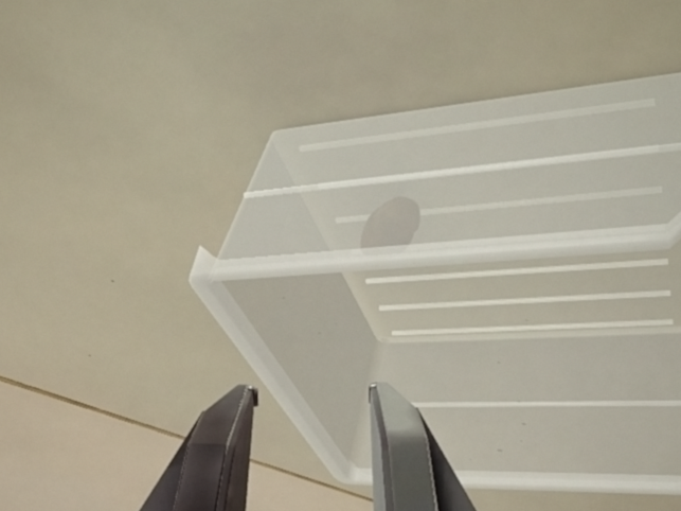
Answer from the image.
- true distance the translucent box at (520,292) to pixel (515,77): 2.7 inches
- pixel (550,492) camera distance: 12.9 inches
- camera-to-translucent box at (520,292) distance: 9.0 inches
- 3D dist pixel (202,352) to pixel (550,492): 5.6 inches
- Euclidean pixel (397,99)–pixel (84,359): 6.9 inches
- pixel (397,99) distance to camera: 7.4 inches
- depth at pixel (202,352): 11.4 inches
- d(pixel (144,124), pixel (45,130)): 1.1 inches
